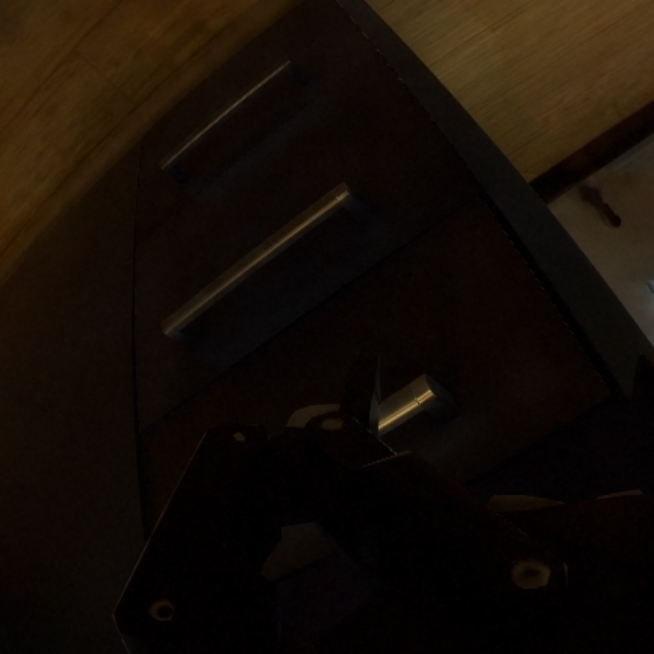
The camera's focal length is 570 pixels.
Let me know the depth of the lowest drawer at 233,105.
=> Roughly 51.9 cm
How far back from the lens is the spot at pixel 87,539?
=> Roughly 41.7 cm
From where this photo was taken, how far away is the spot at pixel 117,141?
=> Roughly 82.8 cm
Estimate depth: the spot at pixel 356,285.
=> Roughly 36.2 cm
